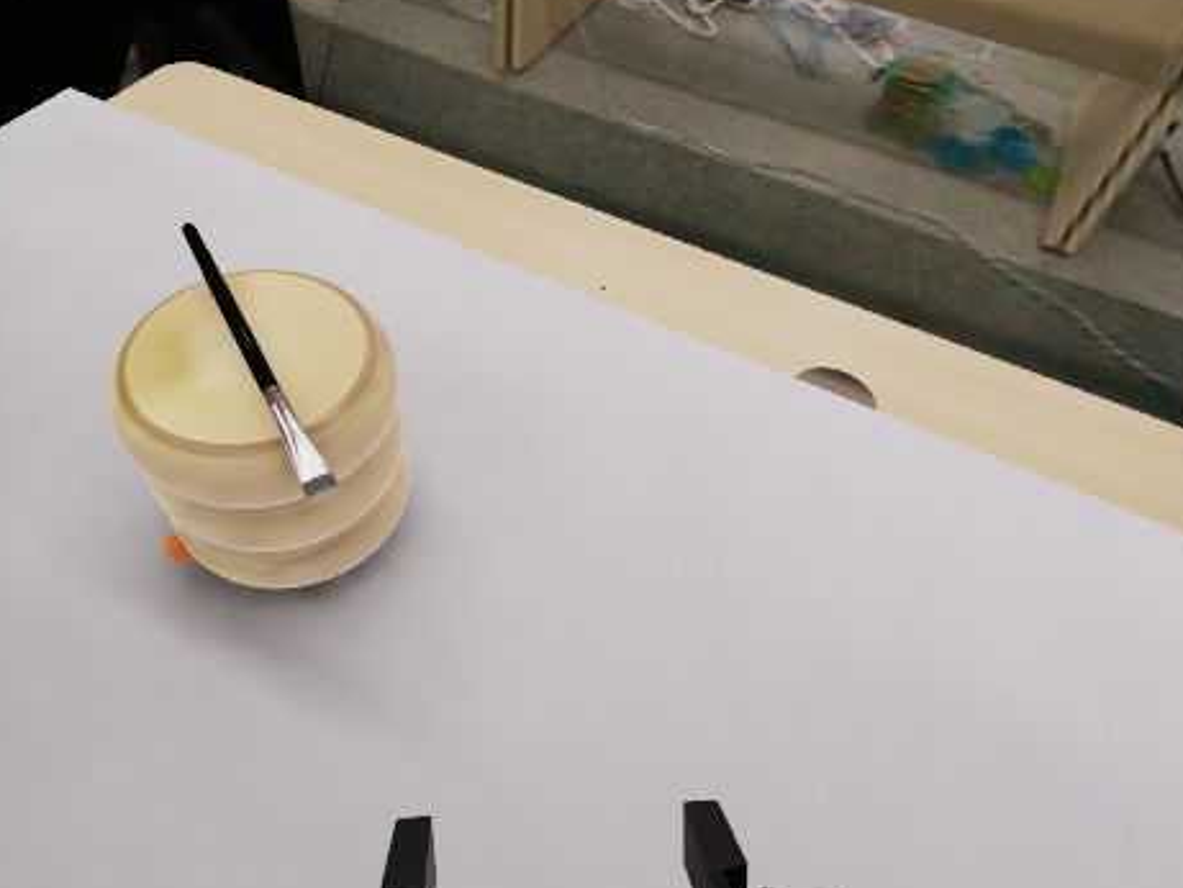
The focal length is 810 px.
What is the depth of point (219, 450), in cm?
26.9
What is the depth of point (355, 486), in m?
0.309
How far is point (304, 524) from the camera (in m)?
0.303
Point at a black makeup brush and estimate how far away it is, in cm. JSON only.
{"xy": [298, 442], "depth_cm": 26.6}
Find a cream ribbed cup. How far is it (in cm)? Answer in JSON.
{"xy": [168, 391], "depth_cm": 28.1}
